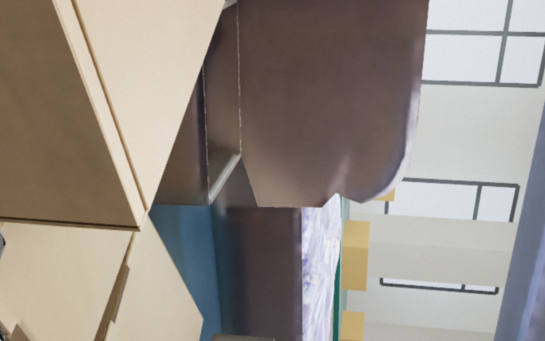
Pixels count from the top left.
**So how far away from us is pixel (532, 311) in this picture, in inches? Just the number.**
56.1

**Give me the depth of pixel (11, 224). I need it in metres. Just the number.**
0.237

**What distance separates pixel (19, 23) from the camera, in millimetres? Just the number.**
149

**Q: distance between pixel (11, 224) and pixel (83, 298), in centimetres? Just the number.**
7.5

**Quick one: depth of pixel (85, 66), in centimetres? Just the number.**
15.9

